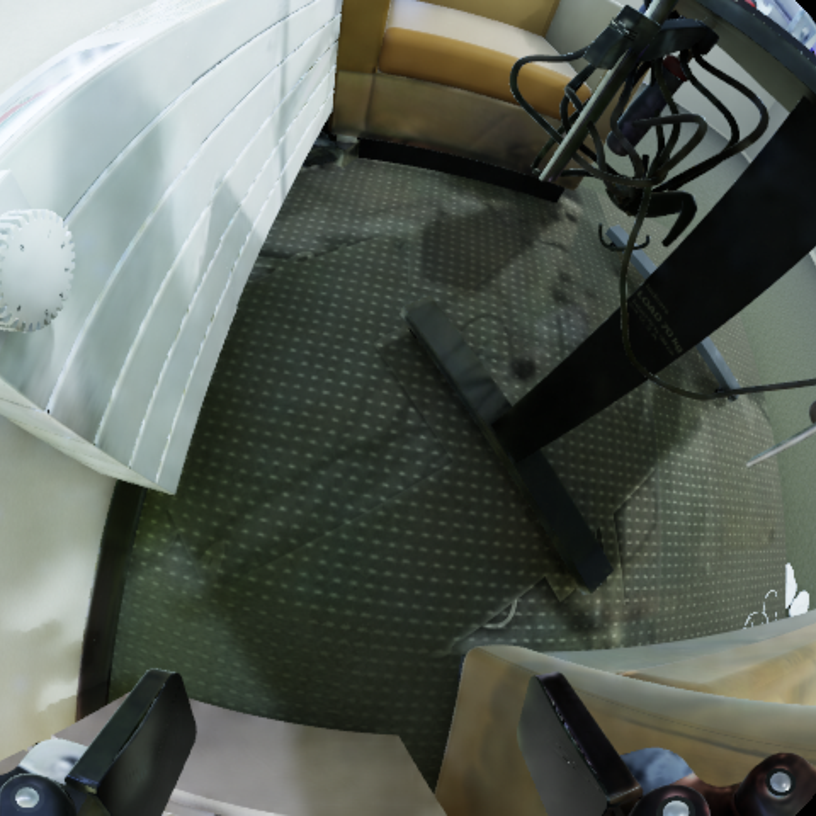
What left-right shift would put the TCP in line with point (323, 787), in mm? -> left: 42 mm
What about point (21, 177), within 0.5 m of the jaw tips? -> yes
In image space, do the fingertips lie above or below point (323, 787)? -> above
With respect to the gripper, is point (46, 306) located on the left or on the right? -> left
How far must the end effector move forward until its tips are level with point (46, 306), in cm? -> roughly 8 cm
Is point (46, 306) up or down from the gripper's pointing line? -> up
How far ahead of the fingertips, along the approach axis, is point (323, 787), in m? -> roughly 0.20 m
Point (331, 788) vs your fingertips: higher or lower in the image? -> lower
